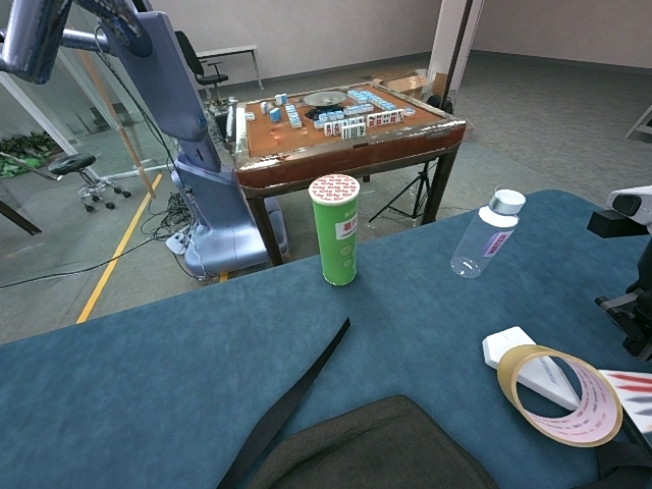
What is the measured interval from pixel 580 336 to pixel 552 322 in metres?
0.034

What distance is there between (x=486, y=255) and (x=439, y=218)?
1.460 metres

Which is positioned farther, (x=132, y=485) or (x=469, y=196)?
(x=469, y=196)

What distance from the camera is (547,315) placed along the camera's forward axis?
1.209 ft

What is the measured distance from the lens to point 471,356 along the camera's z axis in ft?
1.104

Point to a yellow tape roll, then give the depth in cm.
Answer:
[581,431], 24.3 cm

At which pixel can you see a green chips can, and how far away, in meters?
[343,246], 0.359 meters

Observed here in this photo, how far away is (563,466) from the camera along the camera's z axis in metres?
0.253

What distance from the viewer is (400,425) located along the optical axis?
0.259 meters

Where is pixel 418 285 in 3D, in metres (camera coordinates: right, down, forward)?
(0.176, 0.079, 0.426)

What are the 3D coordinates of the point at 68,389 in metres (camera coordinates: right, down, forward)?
(-0.404, 0.228, 0.350)

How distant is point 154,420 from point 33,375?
0.253 metres

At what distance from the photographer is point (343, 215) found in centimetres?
31.3

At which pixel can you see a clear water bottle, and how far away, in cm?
[470, 250], 37.6 cm

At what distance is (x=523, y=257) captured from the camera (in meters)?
0.451

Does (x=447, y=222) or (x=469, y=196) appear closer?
(x=447, y=222)

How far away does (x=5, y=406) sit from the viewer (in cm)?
34.1

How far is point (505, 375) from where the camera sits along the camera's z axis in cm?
27.8

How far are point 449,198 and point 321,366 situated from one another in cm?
191.0

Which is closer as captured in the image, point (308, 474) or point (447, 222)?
point (308, 474)
